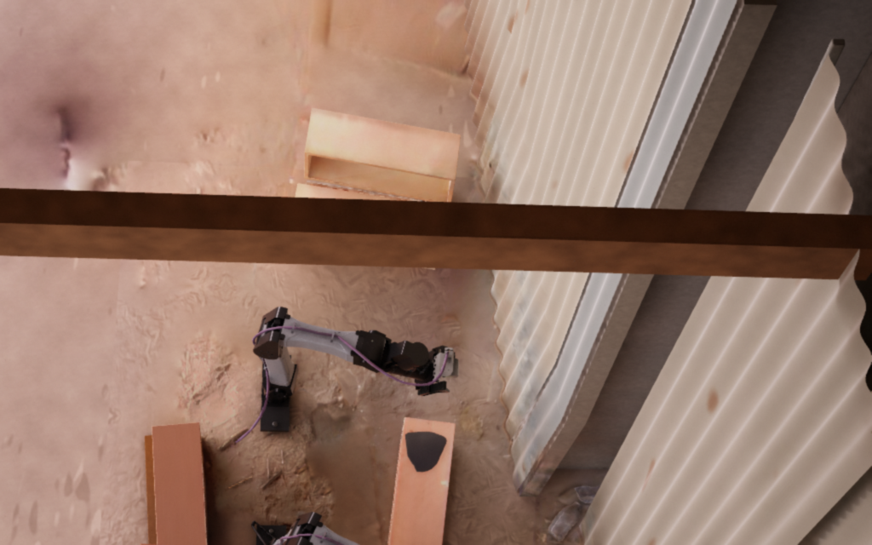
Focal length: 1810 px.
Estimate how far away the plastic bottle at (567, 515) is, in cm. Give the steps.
Physical size ≈ 10.7 cm
Opposite edges: (553, 535), (578, 503)
Size in pixels = √((578 - 553)² + (535 - 503)²) = 41 px
Depth = focal length × physical size / size in pixels = 1810 × 10.7 / 41 = 472.4 cm
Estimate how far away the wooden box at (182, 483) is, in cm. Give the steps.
Physical size ≈ 11.8 cm
Opposite edges: (154, 485), (203, 483)
Size in pixels = √((203 - 154)² + (485 - 483)²) = 49 px
Depth = focal length × physical size / size in pixels = 1810 × 11.8 / 49 = 435.9 cm
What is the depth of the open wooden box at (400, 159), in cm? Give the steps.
Physical size ≈ 39.5 cm
Opposite edges: (305, 142), (456, 170)
Size in pixels = √((456 - 305)² + (170 - 142)²) = 154 px
Depth = focal length × physical size / size in pixels = 1810 × 39.5 / 154 = 464.3 cm
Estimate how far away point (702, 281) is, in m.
3.587
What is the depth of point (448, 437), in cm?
451.0
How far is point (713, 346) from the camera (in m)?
3.200
